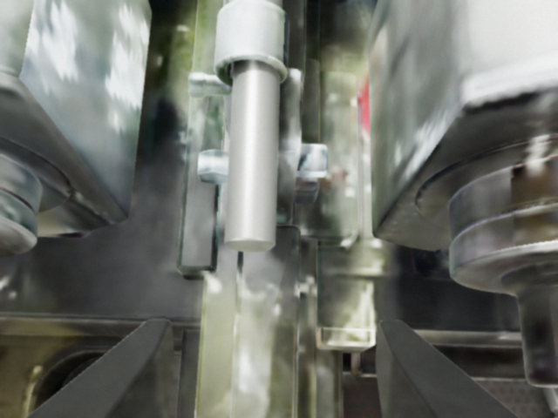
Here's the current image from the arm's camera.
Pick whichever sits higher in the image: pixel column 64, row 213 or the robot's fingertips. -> Pixel column 64, row 213.
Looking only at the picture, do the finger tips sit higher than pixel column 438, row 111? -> No.
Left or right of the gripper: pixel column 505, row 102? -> Right.
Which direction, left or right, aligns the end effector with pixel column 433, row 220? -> Right.
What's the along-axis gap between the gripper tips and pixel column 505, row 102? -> About 1.4 cm.
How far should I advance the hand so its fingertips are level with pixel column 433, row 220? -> About 6.6 cm.
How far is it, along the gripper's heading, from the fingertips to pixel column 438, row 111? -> About 3.0 cm.
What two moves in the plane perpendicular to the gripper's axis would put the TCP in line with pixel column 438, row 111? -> Right: 3.4 cm and up: 3.6 cm.
